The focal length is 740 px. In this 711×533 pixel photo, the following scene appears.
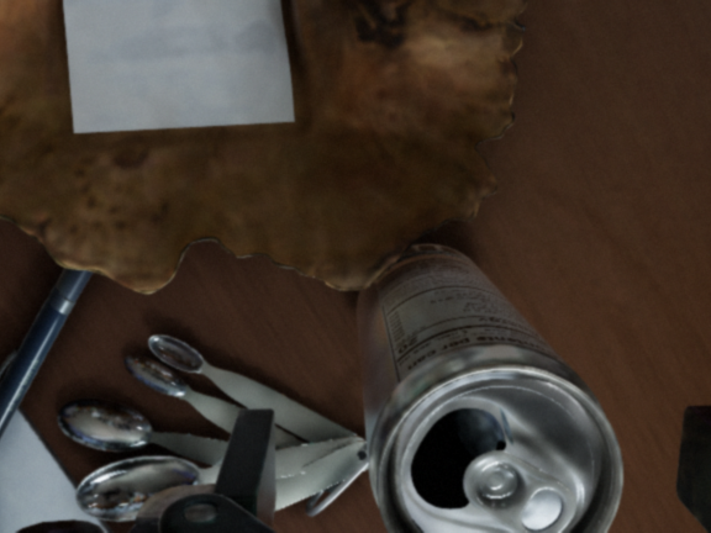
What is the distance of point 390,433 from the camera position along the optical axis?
0.159 meters

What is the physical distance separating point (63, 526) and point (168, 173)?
0.174m

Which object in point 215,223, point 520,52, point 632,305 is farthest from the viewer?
point 632,305

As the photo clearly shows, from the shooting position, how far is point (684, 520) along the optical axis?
335 millimetres

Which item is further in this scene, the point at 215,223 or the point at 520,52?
the point at 520,52

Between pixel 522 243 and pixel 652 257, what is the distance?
55 mm

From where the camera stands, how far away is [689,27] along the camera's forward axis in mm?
293

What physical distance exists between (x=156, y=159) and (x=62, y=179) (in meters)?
0.032

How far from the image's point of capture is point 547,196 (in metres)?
0.305

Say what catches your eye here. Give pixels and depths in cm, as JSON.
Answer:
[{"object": "dark blue pen", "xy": [70, 281], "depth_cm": 29.7}]

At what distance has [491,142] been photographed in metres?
0.300

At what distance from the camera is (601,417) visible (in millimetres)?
159

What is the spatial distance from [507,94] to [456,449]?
0.390 feet

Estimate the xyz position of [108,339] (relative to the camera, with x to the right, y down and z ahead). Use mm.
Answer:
(-105, 31, 313)

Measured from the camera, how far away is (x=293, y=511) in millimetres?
331

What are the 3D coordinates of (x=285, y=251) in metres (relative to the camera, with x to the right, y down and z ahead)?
(-0.024, -0.005, 0.256)

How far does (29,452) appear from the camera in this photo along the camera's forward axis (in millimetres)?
320
